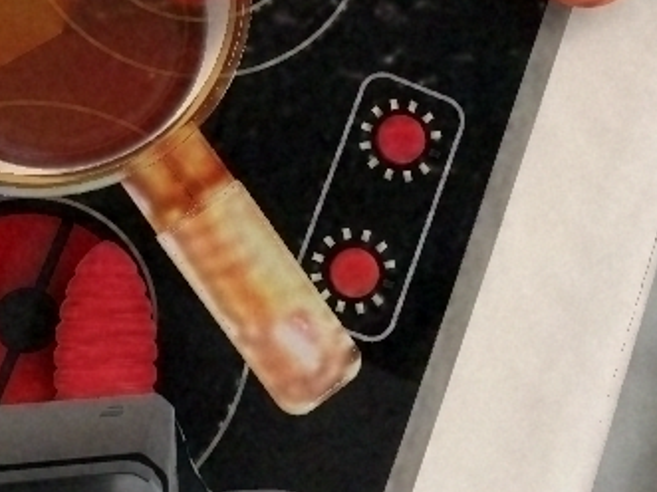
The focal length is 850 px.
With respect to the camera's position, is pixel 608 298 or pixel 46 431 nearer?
pixel 46 431

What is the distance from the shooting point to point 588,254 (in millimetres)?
232

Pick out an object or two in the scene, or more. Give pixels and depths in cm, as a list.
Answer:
- fork (124, 328): 19.4 cm

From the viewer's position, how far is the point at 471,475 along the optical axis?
22.3 centimetres

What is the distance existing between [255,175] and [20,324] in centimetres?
6.7

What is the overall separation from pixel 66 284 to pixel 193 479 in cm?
11.2

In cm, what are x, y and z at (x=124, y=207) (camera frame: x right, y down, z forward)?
(-5.1, -1.0, 20.9)

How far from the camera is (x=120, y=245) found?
208mm

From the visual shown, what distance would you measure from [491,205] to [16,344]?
12.4 cm

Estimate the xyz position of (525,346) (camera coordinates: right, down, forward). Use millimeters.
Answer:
(52, 26, 227)

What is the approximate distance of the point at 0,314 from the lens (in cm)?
20.3

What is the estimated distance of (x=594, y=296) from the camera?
231 millimetres

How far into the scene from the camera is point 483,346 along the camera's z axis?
22.6 cm

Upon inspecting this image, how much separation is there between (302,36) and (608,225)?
0.321 ft

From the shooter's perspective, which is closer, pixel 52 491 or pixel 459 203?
pixel 52 491

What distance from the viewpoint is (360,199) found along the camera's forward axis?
0.218 meters

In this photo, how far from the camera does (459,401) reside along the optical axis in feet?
0.733
